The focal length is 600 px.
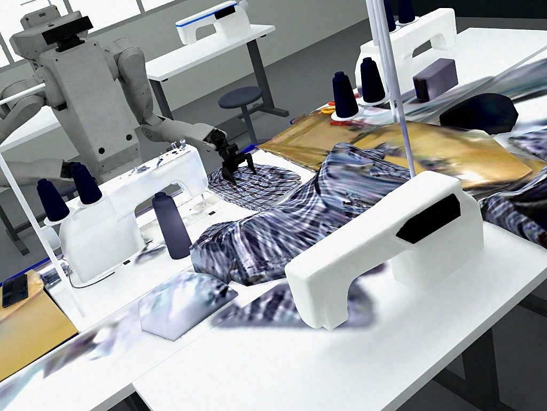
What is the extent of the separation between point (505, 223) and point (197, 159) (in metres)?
1.074

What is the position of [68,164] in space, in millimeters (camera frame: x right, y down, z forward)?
(-802, -162, 2338)

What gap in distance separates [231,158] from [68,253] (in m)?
0.727

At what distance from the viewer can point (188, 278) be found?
1836 mm

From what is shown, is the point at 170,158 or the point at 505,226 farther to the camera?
the point at 170,158

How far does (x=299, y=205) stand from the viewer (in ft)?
6.506

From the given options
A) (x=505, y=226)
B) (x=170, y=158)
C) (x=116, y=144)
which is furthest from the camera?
(x=116, y=144)

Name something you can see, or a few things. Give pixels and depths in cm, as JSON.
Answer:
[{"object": "white sewing machine", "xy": [111, 220], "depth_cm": 204.0}, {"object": "tall navy thread cone", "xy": [167, 217], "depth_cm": 195.2}]

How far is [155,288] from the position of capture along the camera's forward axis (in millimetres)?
1853

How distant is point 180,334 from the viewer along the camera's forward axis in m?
1.653

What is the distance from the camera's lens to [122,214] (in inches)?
80.84

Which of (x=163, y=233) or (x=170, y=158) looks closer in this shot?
(x=163, y=233)

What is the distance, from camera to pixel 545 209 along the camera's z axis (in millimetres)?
1613

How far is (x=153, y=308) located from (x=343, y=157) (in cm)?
81.5

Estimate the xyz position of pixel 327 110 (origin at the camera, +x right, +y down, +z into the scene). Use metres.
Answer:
(0.249, -0.435, 2.749)

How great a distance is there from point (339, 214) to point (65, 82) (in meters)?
1.096

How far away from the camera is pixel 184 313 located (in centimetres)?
170.6

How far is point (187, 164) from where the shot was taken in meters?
2.158
